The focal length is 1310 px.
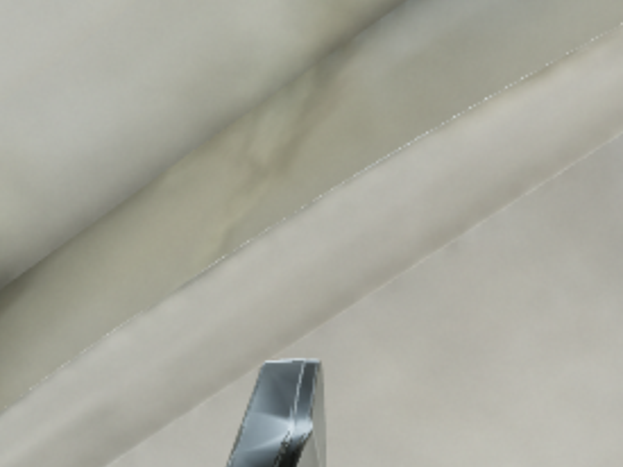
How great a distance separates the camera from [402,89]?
13.12 inches

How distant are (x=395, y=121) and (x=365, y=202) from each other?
42 millimetres

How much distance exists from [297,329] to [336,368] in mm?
144

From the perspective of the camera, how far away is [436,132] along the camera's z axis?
27.7 cm

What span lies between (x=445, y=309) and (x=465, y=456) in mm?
63

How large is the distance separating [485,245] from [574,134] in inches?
5.79

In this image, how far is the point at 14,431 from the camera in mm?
314

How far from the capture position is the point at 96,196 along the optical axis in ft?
1.352

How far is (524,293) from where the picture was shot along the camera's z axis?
0.430m

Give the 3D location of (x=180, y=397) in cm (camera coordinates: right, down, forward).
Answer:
(-3.1, 3.8, 31.0)

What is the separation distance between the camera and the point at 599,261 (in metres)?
0.425

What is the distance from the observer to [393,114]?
0.325 meters

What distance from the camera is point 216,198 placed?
1.185 feet

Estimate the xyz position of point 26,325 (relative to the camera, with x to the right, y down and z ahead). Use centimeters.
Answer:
(-8.2, 2.6, 38.5)

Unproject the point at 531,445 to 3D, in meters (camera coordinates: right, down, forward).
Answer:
(0.078, 0.075, 0.461)

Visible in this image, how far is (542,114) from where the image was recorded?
274 mm
